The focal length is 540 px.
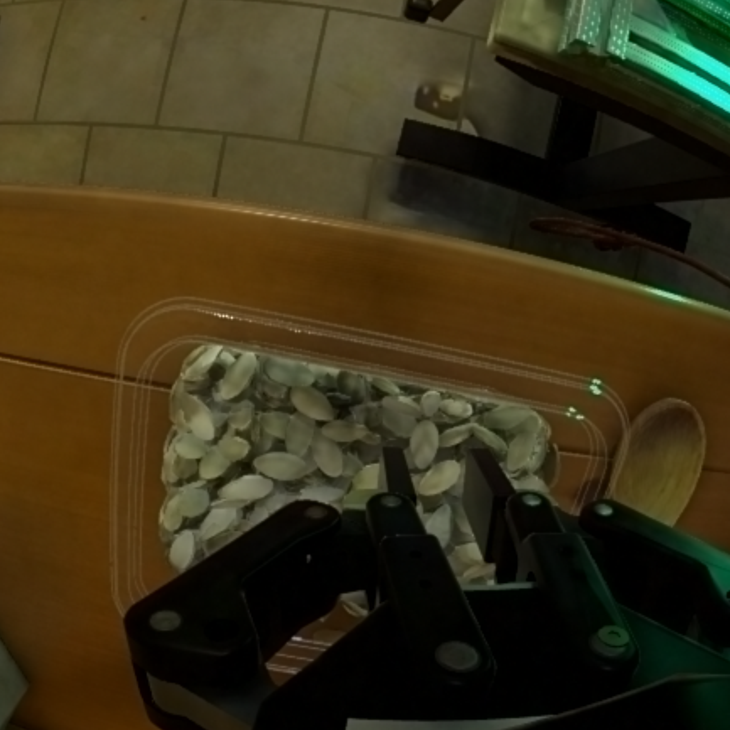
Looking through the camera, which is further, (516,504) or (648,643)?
(516,504)

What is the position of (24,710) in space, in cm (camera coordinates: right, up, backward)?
(-25.8, -26.1, -29.0)

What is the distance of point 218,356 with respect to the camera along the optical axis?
182mm

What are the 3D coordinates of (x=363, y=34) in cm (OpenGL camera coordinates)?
(0.0, 68.4, -97.0)

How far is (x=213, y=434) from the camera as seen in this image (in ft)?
0.614

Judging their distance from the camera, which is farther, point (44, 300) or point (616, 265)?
point (616, 265)

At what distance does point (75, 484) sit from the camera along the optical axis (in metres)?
0.244

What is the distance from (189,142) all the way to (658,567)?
44.08 inches

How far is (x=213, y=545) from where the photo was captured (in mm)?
196

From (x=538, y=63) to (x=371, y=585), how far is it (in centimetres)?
36.9

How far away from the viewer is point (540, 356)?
235mm

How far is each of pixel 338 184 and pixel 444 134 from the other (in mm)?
249

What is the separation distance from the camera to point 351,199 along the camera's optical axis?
1.050m

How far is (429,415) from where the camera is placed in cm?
19.8

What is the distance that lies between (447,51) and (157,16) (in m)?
0.627

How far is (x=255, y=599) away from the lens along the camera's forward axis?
96 millimetres

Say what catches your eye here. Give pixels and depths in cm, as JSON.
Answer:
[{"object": "power cord", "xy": [599, 236], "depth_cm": 43.2}, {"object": "clear plastic container", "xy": [171, 321], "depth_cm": 15.7}]

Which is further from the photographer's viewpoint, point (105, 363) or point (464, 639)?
point (105, 363)
